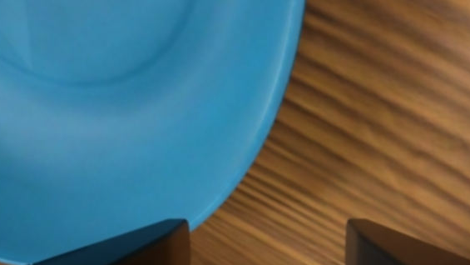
- move to point (45, 42) in tool frame (inches): left by 3.1 / up by 1.1 / forward by 3.1
